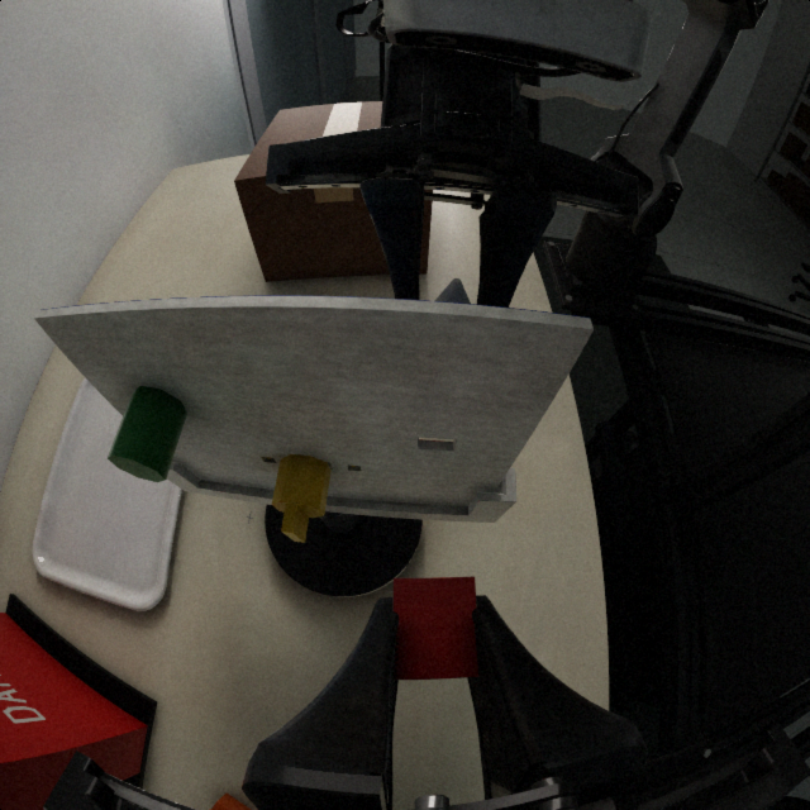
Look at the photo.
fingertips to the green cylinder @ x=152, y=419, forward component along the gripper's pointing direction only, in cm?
Roughly 3.9 cm
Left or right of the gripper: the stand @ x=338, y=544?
Left
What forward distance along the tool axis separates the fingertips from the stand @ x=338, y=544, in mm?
Roughly 167 mm
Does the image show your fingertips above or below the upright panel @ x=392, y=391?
Below
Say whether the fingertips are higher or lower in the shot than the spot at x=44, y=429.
Lower
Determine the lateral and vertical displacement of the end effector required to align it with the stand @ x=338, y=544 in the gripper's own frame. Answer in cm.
6.1 cm to the left, 8.3 cm down
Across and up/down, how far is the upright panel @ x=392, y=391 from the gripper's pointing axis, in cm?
1.3 cm to the left, 6.6 cm up
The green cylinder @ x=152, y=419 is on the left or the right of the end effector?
Left
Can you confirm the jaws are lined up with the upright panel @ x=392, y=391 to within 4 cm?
No
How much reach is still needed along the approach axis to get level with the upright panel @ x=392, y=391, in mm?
Roughly 38 mm
